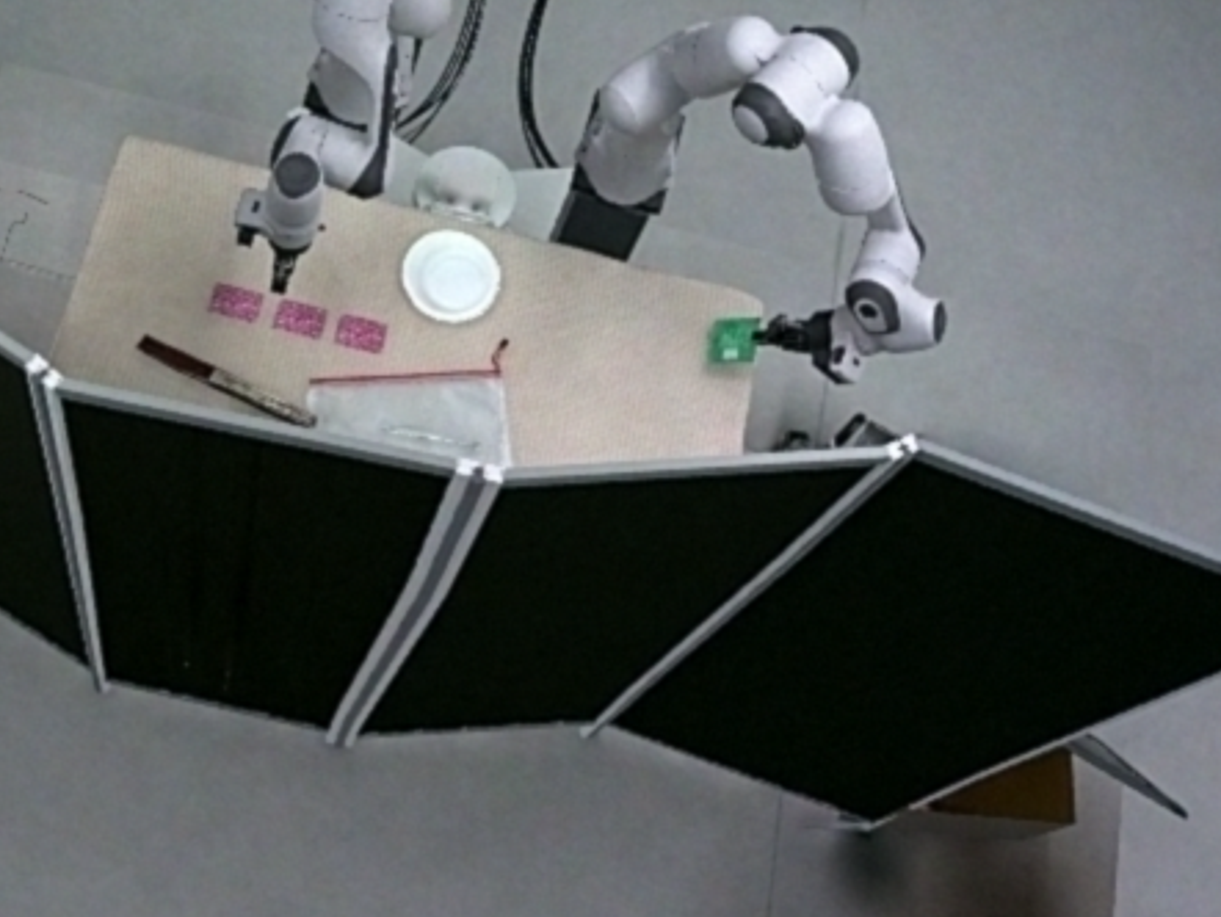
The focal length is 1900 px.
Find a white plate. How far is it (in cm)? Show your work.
Location: (465, 272)
Endpoints: (403, 276), (500, 276)
Span in pixels = 500 - 403 = 97 px
Physical span ≈ 17.0 cm
Distance = focal length * physical span / span in pixels = 1900 * 17.0 / 97 = 333.0 cm
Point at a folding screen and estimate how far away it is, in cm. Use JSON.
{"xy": [716, 628], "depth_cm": 298.0}
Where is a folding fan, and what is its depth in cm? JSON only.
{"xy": [308, 421], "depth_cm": 316.2}
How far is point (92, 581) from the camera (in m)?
2.901
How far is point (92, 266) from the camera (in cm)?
323.7
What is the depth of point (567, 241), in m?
3.590
